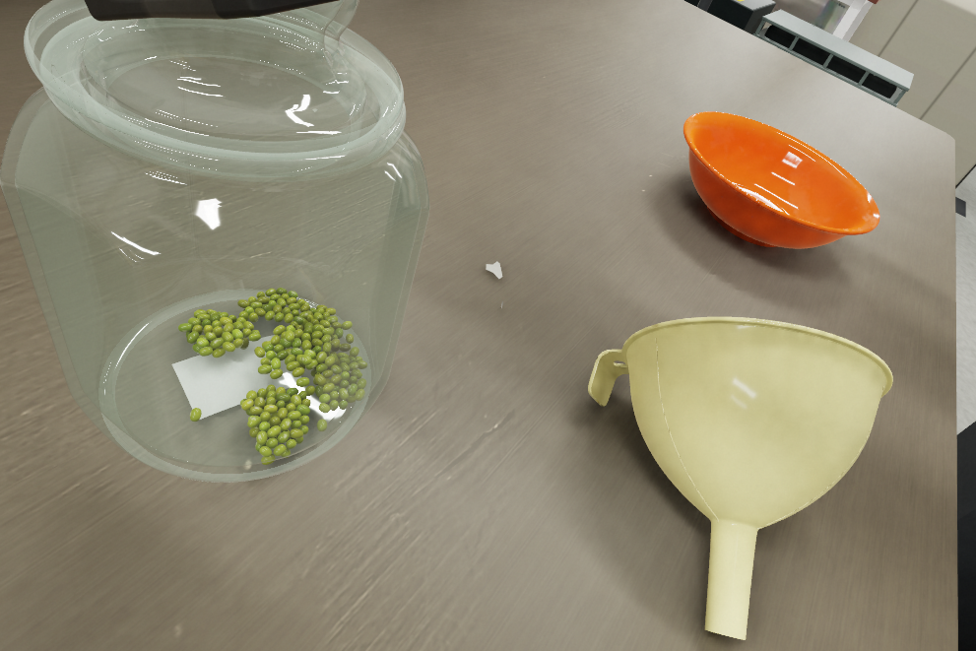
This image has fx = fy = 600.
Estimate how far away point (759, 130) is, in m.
0.557
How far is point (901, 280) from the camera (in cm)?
54.1
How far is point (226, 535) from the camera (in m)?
0.215
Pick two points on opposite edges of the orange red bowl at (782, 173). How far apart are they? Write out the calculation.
True size ≈ 14.1 cm
Opposite edges: (689, 148), (860, 234)
Size in pixels = √((860 − 689)² + (234 − 148)²) = 191 px
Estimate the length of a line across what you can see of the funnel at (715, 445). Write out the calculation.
True size ≈ 11.3 cm
Opposite edges: (593, 369), (810, 504)
Size in pixels = √((810 − 593)² + (504 − 369)²) = 256 px
